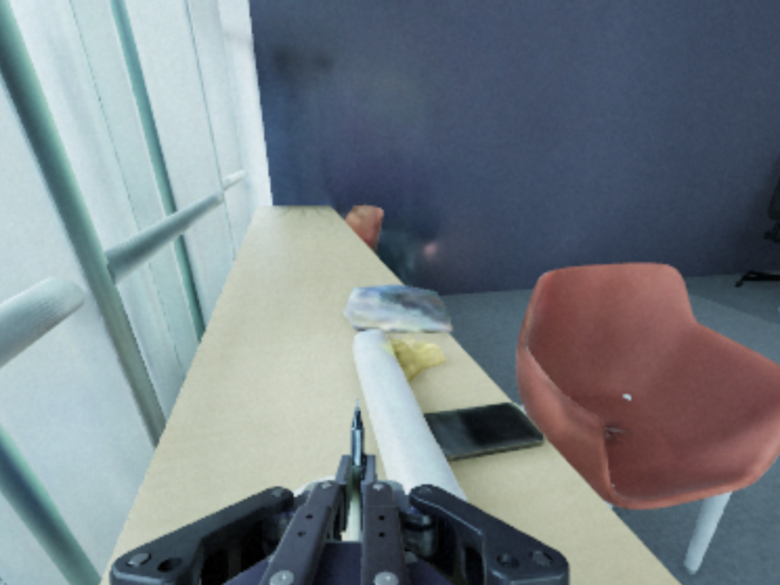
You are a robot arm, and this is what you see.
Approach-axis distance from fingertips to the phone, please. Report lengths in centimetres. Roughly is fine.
24
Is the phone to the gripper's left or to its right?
right
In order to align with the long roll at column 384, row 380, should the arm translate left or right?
right
